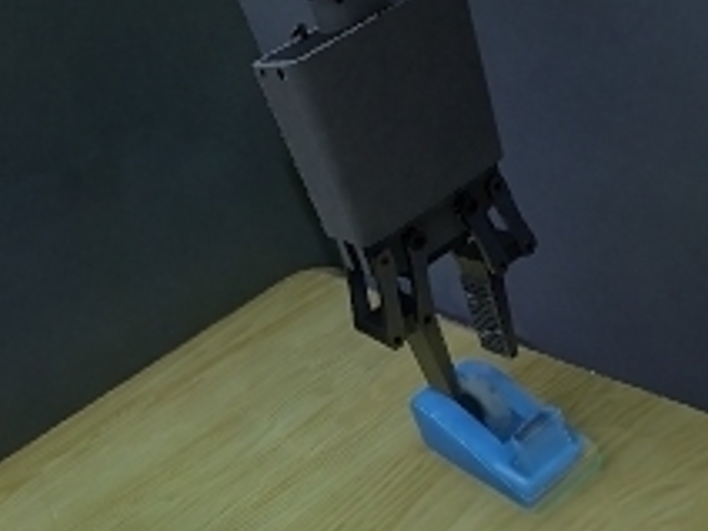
Let me know the depth of point (328, 218). Spell it out.
Three hundred sixty-eight millimetres
Depth reading at point (419, 292)? Spell it out.
Three hundred eighty-two millimetres
Is the blue tape dispenser near (549, 445) less than 300 millimetres from the camera? True or false?
False
How far away does point (536, 435) sit from the point where this was shot? Spell it out.
Four hundred ten millimetres
Roughly how far is the blue tape dispenser near (549, 445) from point (328, 218) in the actual scene? Spell it out.
One hundred seventy-eight millimetres
how far away is point (382, 18) from the camera in this shot
Spell it out.
Three hundred twenty-eight millimetres
From this vantage point, how far off is point (452, 21)? Spell it out.
Three hundred forty-nine millimetres
